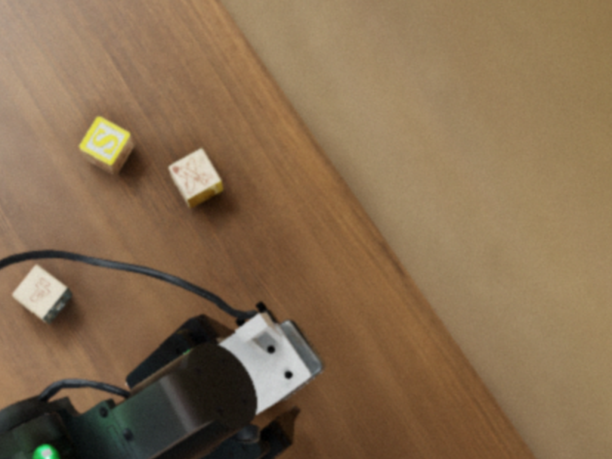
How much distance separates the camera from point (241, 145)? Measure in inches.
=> Approximately 43.2 inches
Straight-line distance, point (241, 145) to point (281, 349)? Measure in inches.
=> Approximately 9.2 inches
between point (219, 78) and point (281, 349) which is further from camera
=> Point (219, 78)
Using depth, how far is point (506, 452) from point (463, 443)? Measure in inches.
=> Approximately 1.3 inches
